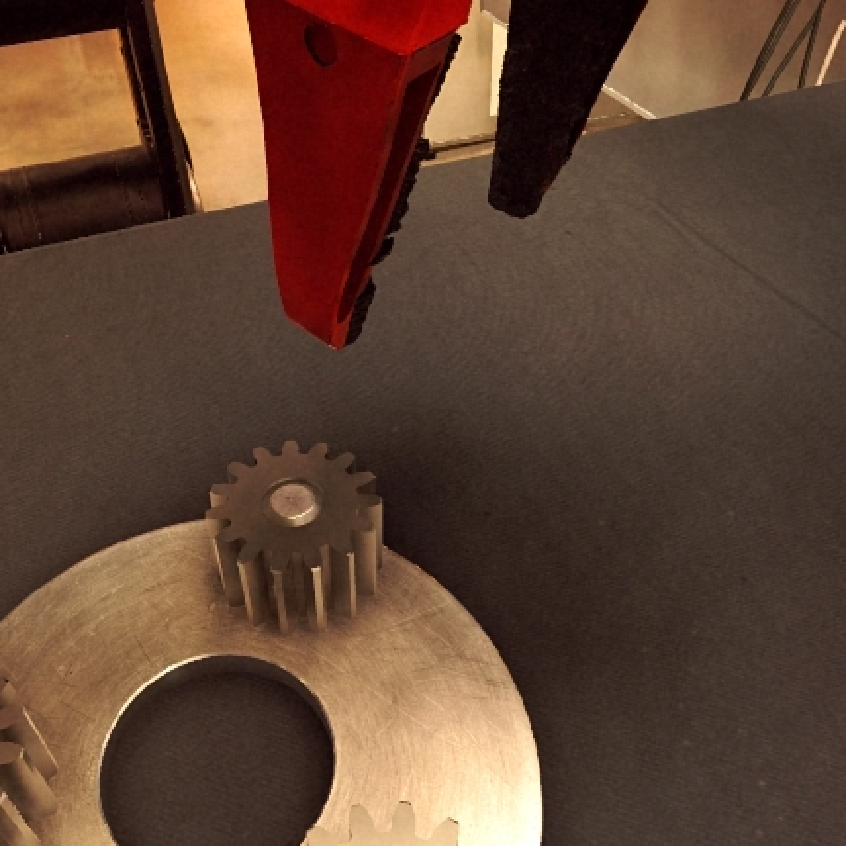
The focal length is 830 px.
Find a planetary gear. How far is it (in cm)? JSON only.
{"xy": [247, 543], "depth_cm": 19.0}
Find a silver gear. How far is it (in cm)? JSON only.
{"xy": [6, 749], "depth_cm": 15.7}
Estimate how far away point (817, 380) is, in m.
0.268
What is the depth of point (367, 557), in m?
0.197
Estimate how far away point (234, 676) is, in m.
0.202
